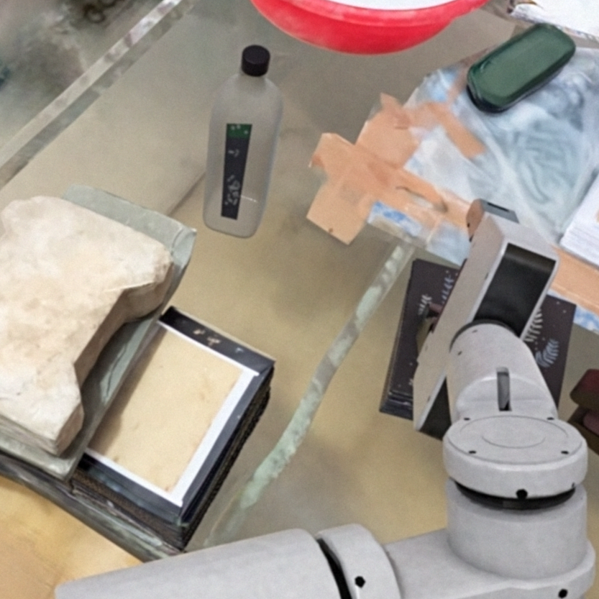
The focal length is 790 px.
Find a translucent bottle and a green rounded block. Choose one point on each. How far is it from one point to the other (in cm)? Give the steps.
Translucent bottle: pixel (252, 101), depth ≈ 78.3 cm
Green rounded block: pixel (503, 81), depth ≈ 108.5 cm
Gap in the image plane ≈ 36.8 cm
Depth gap = 108.5 − 78.3 = 30.2 cm
Distance = √(gap in the image plane² + depth gap²) = √(36.8² + 30.2²) = 47.6 cm
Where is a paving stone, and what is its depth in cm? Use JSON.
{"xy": [19, 318], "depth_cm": 61.9}
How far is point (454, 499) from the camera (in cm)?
38.8
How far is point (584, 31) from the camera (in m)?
1.189
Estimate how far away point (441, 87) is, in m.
1.116
